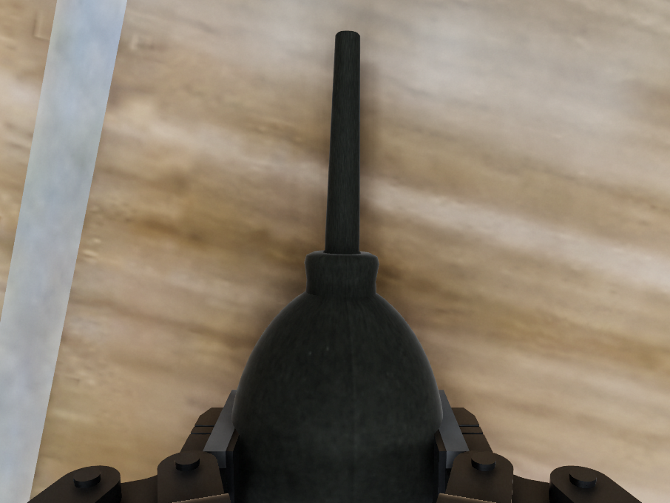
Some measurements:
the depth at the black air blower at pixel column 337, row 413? 129 mm
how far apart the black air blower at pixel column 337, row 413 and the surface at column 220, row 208 71 mm
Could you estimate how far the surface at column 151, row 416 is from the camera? 184 mm
